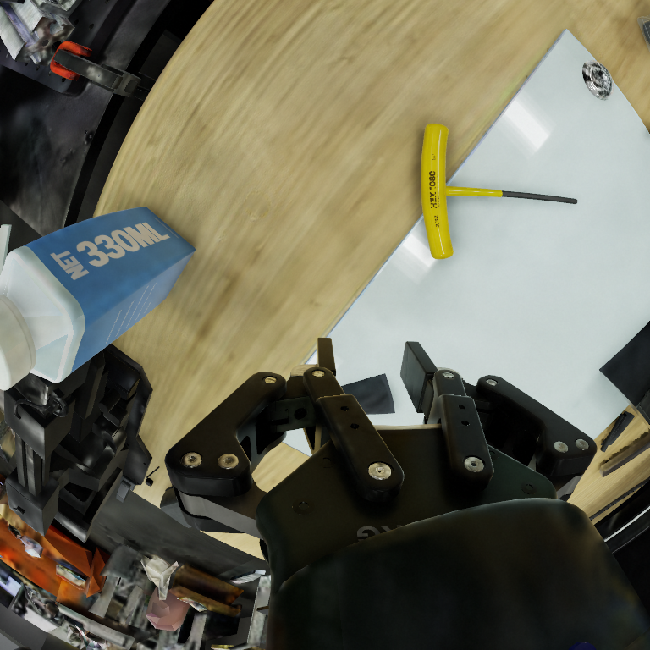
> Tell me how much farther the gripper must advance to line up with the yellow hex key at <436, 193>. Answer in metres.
0.024m in the pointing direction.
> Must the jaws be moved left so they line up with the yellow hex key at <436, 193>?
no
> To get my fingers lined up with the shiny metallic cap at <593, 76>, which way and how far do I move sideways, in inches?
6.3in right to line up with the shiny metallic cap at <593, 76>.
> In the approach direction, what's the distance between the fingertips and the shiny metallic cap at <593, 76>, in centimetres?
I'd say 1.3cm.
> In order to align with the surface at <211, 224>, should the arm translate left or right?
Left.
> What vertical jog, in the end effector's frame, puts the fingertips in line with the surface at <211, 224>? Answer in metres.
In the tool frame, the vertical correction needed to align with the surface at <211, 224> is 0.067m up.
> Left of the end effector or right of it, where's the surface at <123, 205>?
Left, as far as I can tell.
